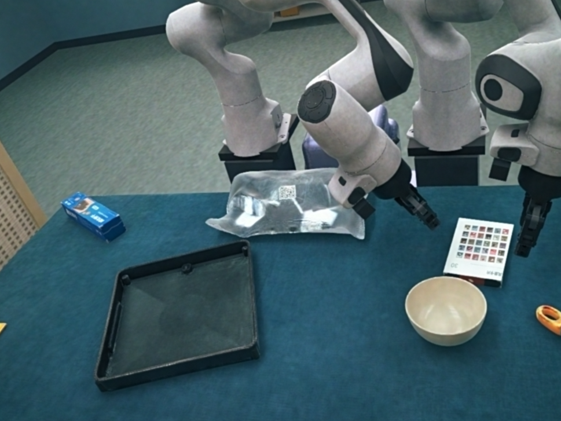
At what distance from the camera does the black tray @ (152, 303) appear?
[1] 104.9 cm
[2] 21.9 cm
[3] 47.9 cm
1
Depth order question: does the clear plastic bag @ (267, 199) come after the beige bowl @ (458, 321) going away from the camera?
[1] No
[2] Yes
2
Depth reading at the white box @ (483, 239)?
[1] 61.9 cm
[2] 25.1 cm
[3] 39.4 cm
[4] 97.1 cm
4
